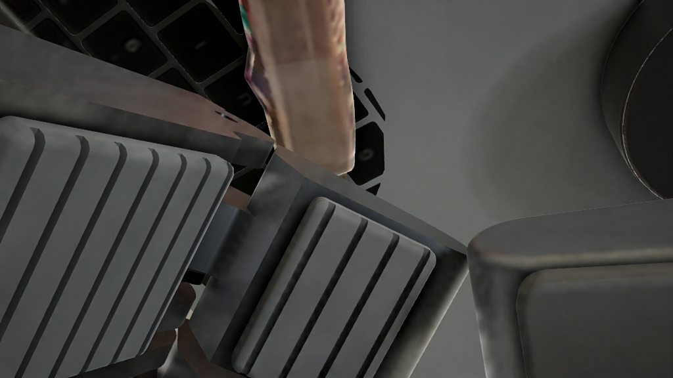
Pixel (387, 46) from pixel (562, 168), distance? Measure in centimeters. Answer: Around 6.3 cm.
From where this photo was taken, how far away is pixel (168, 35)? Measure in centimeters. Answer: That's 17.7 cm.
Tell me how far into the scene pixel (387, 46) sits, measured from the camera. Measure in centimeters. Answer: It's roughly 17.5 cm from the lens.
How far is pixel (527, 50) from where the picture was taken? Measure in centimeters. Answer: Estimated at 17.3 cm.
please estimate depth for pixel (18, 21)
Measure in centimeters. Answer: The depth is 17.6 cm.
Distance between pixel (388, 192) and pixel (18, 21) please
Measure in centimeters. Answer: Approximately 11.2 cm.
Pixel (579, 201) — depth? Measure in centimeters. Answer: It's roughly 20.0 cm from the lens.
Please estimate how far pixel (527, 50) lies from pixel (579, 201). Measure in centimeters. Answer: Close to 5.3 cm.
